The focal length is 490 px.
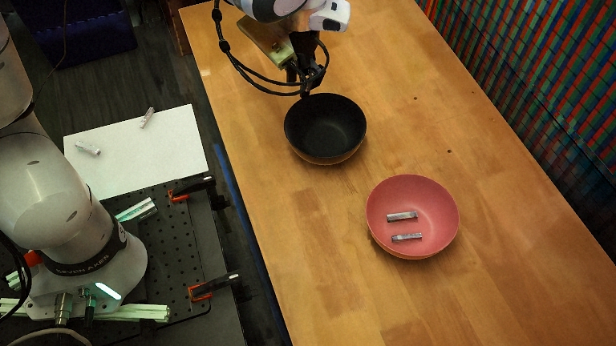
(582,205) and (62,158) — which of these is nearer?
(62,158)

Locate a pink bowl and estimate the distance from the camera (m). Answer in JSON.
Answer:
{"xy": [403, 194], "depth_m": 0.970}

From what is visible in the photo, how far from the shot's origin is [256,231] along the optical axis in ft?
3.136

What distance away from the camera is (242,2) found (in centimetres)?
74.0

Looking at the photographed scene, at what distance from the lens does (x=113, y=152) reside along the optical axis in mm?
1098

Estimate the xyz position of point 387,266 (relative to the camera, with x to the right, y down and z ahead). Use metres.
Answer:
(0.147, 0.173, 0.910)

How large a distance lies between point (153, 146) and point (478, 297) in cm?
74.6

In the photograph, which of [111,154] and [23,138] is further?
[111,154]

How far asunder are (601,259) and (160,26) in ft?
6.927

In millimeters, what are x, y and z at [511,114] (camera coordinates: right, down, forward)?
(587, -168, 1417)

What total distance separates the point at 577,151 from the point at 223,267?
0.911m

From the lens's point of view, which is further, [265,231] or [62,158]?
[265,231]

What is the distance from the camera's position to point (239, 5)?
75.3 cm

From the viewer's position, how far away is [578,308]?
0.859m

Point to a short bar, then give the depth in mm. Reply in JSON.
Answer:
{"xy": [411, 216], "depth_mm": 946}

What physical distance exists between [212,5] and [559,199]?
0.973 m

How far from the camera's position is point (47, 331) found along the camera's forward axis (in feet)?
2.192

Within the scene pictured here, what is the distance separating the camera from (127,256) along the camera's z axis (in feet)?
2.807

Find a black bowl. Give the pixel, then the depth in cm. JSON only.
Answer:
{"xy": [320, 142], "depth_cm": 106.1}

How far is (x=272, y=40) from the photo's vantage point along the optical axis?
84.0 centimetres
